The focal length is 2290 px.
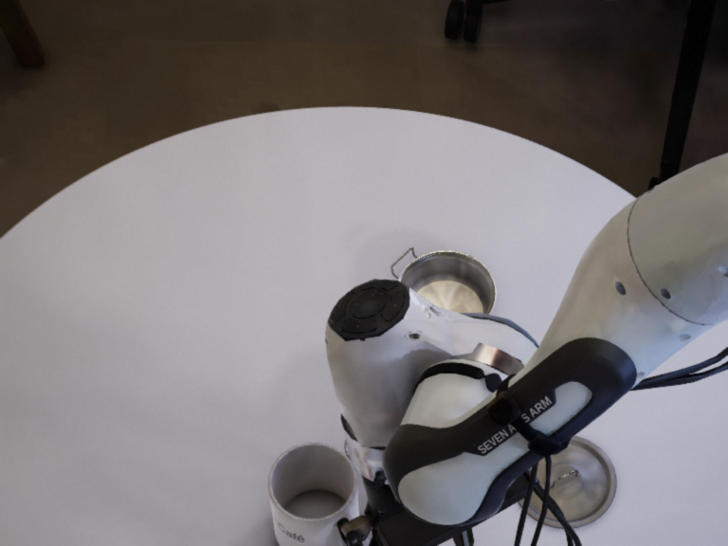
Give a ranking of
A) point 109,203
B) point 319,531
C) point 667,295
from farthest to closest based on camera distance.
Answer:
point 109,203
point 319,531
point 667,295

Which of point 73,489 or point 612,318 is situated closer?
point 612,318

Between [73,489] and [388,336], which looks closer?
[388,336]

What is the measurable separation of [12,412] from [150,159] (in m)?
0.32

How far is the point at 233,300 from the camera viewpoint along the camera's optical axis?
232.7 centimetres

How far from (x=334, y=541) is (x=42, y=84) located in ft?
4.69

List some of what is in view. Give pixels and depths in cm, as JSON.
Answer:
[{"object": "wooden furniture leg", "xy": [13, 20], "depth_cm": 330.4}]

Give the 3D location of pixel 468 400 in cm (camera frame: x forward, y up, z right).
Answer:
(180.0, -10.0, 8.2)

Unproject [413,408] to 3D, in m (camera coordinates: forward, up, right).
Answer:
(1.817, -0.107, 0.039)

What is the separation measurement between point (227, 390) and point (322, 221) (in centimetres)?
21.8

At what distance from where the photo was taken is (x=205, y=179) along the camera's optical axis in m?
2.41

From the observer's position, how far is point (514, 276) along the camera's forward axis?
233.3 cm

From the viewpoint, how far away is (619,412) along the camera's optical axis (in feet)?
7.38

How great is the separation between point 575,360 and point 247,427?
0.65m

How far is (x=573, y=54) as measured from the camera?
11.117ft

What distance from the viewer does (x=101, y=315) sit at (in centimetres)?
232.3

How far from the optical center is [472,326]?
184.8cm

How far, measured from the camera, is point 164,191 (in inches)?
94.49
